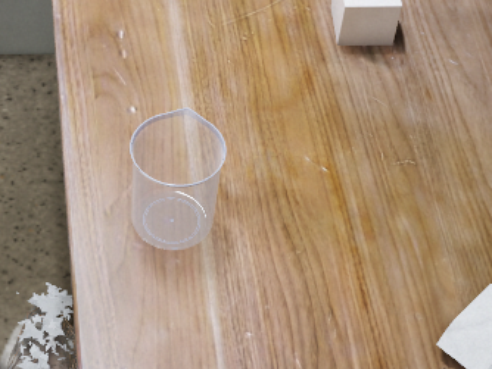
### What width must the gripper clear to close on the clear measuring cup? (in meters)
0.07 m

### What is the distance between the camera and the clear measuring cup? (in meters)
1.23 m

### Quick question, how long is the clear measuring cup? (in meters)
0.11 m

